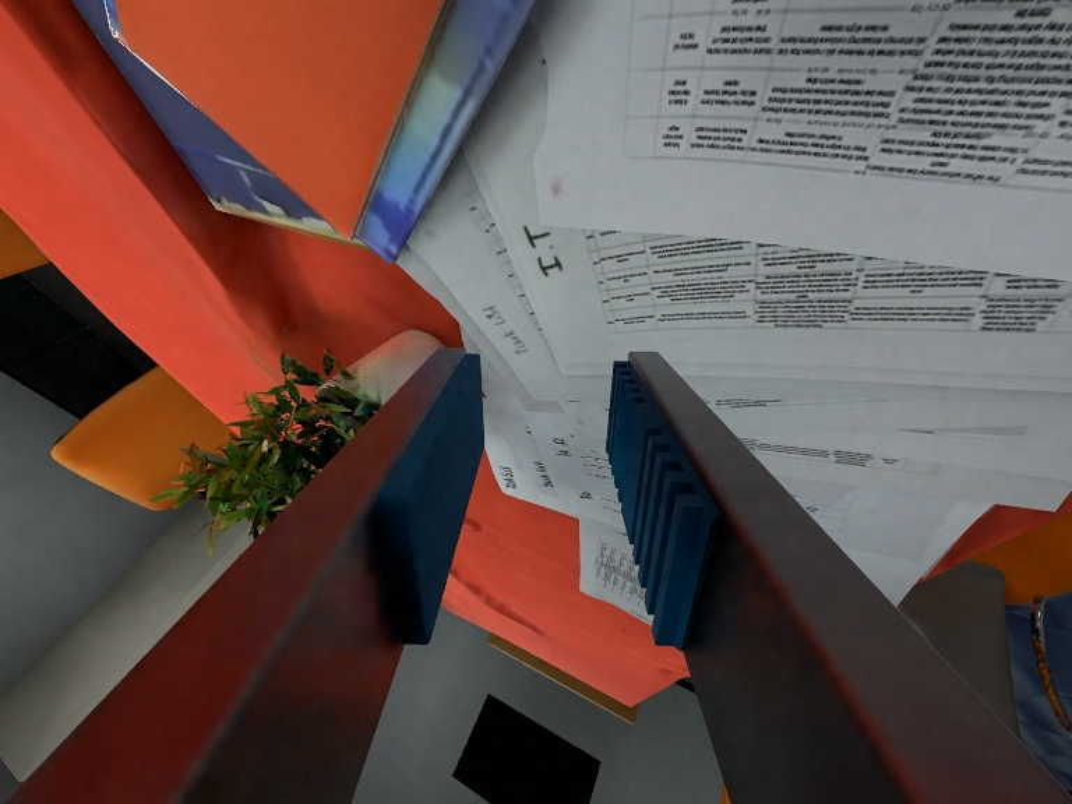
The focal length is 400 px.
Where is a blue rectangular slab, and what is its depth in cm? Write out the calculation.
Pixel: (445, 90)
Endpoints: (407, 102), (465, 133)
Size in pixels = √((465 − 407)² + (133 − 102)²) = 66 px
Actual size ≈ 2.9 cm
Distance from the camera = focal length × actual size ÷ size in pixels = 400 × 2.9 ÷ 66 = 17.6 cm
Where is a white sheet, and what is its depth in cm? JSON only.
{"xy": [459, 246], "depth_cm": 26.0}
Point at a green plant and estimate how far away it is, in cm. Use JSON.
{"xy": [377, 384], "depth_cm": 34.2}
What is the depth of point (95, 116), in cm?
25.5
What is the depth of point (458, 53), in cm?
16.1
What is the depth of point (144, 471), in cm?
111.5
